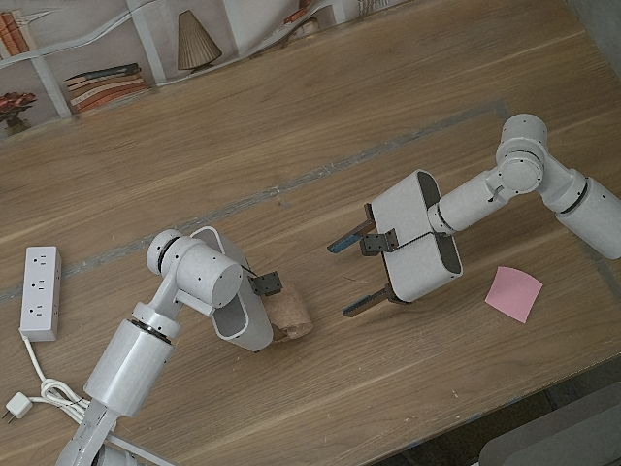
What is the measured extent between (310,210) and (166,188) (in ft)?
0.791

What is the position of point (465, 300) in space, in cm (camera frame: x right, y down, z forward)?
(24.5, 10.7, 166.8)

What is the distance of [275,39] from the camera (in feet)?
6.078

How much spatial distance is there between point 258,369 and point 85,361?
10.37 inches

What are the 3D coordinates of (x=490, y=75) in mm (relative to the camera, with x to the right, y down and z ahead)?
(319, -280, 1868)

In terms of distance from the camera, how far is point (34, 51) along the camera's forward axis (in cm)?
161.5

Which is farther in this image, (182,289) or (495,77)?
(495,77)

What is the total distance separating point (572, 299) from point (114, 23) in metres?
0.844

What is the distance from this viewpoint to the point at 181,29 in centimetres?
173.4

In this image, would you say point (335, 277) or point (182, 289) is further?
point (335, 277)

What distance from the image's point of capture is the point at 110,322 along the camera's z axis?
1.635 m

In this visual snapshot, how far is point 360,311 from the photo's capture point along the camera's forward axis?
149.4cm

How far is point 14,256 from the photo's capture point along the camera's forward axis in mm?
1682

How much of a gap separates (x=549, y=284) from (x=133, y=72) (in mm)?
765

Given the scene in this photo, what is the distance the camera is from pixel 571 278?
5.546 feet

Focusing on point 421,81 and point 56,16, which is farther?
point 421,81

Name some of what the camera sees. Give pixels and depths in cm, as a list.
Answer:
- pink sticky note (521, 286): 167.5 cm
- white power strip (39, 324): 158.1 cm

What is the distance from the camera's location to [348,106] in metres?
1.830
